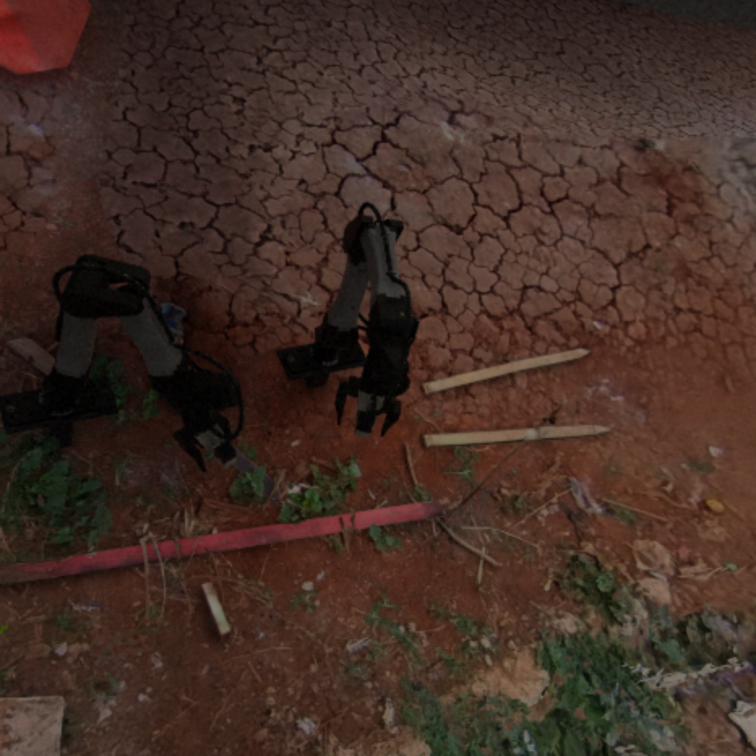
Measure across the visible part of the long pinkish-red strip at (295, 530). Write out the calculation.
Physical span ≈ 65.6 cm
Endpoints: (159, 551), (442, 508)
Span in the image = √((442 - 159)² + (551 - 508)²) = 286 px
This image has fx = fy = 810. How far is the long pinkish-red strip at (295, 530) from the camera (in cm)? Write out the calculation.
Distance from the camera = focal length · physical span / span in the image = 810 · 65.6 / 286 = 185.8 cm
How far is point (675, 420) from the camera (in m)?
2.558
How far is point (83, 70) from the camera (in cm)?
238.8
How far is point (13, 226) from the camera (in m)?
2.001
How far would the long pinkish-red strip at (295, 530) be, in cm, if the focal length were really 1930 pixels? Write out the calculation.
Distance from the camera = focal length · physical span / span in the image = 1930 · 65.6 / 286 = 442.7 cm
